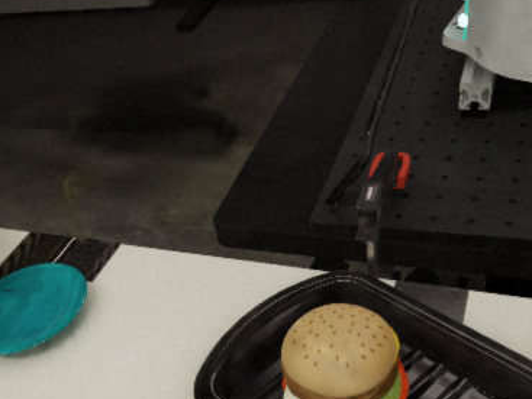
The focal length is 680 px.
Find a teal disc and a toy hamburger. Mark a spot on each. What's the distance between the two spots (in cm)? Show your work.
Teal disc: pixel (25, 303), depth ≈ 56.4 cm
Toy hamburger: pixel (335, 356), depth ≈ 37.9 cm
Difference across the image ≈ 21.9 cm
Depth difference = 56.4 - 37.9 = 18.5 cm
Total distance = √(difference across the image² + depth difference²) = √(21.9² + 18.5²) = 28.7 cm
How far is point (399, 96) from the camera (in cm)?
65.6
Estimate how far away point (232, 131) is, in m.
2.21
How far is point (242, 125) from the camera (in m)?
2.23
